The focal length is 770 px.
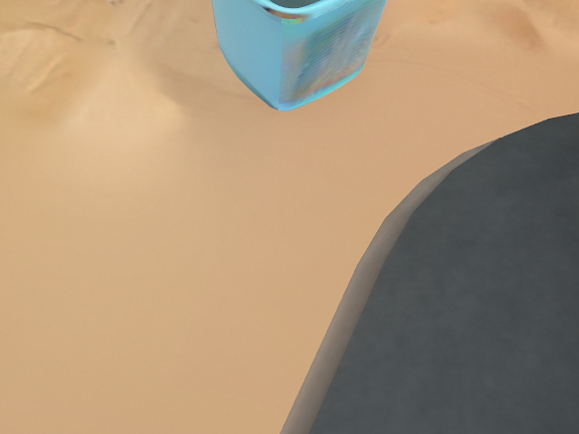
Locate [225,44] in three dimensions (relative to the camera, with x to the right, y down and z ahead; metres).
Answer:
(-0.054, -0.146, 0.654)

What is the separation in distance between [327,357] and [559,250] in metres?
0.10

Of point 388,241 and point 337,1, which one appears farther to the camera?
point 337,1

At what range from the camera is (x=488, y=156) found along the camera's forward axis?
1.150ft

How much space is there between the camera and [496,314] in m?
0.29

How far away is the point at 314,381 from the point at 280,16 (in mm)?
299

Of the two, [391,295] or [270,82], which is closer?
[391,295]

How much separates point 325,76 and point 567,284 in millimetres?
377

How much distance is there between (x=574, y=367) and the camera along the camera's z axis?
282 millimetres

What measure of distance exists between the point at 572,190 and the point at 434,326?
0.09 metres

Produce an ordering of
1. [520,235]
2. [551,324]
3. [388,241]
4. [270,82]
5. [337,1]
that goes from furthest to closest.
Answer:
[270,82] → [337,1] → [388,241] → [520,235] → [551,324]

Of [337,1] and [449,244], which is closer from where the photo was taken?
[449,244]

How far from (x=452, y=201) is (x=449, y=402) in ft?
0.31

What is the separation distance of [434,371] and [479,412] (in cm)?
2.1

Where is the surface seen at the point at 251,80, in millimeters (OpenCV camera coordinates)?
(-32, -115, 652)

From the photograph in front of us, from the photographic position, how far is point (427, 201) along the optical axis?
1.111ft

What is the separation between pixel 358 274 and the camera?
34.9 cm

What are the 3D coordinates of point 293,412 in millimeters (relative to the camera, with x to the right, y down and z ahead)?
(1, 81, 321)

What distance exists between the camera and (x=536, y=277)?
30.2cm

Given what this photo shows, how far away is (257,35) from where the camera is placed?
58.5 cm

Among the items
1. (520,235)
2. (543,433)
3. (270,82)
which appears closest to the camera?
(543,433)

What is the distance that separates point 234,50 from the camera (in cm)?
64.1

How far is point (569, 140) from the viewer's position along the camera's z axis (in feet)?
1.15
